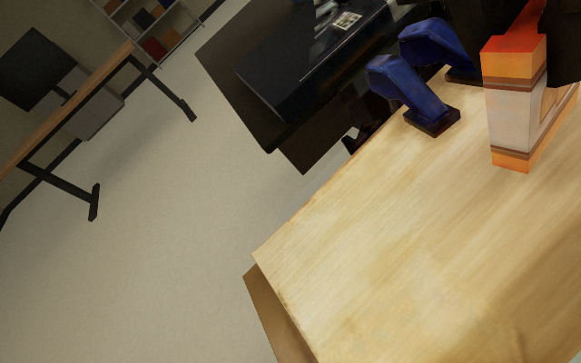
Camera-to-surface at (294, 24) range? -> 24.2 in
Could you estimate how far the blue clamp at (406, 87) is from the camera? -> 7.8 in
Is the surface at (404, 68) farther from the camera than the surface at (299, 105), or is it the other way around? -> The surface at (299, 105)
